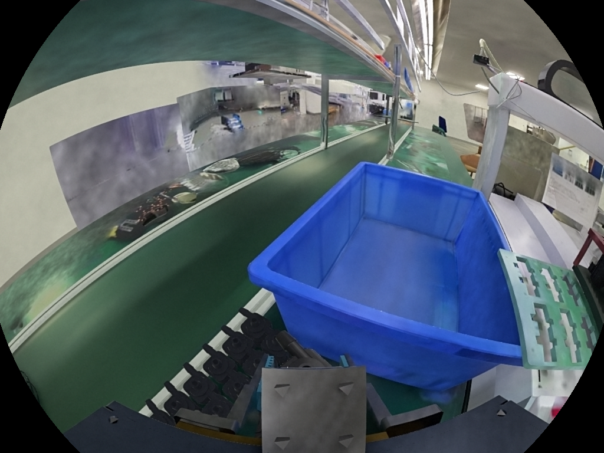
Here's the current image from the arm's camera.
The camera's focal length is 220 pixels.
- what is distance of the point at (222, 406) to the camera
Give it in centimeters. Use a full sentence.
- Measured from the camera, the point at (222, 406) is 19.4 centimeters away.
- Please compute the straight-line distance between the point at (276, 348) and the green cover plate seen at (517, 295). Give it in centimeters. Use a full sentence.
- The segment joining the point at (276, 348) and the green cover plate seen at (517, 295) has a length of 32.5 centimeters.
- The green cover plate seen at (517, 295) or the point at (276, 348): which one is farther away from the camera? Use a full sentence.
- As for the green cover plate seen at (517, 295) and the point at (276, 348), the farther away is the point at (276, 348).
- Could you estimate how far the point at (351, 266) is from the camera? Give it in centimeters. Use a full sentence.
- In this image, the depth of the point at (351, 266) is roughly 45.8 centimeters.
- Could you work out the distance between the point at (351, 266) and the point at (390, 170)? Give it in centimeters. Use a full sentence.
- As the crow flies, the point at (351, 266) to the point at (390, 170) is 27.7 centimeters.
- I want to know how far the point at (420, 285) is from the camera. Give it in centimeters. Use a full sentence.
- Measured from the camera, the point at (420, 285) is 39.8 centimeters away.
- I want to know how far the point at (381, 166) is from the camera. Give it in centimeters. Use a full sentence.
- The range from the camera to the point at (381, 166) is 54.2 centimeters.
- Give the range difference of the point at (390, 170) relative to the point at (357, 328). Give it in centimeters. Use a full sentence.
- Along the depth axis, the point at (390, 170) lies beyond the point at (357, 328) by 32.0 centimeters.
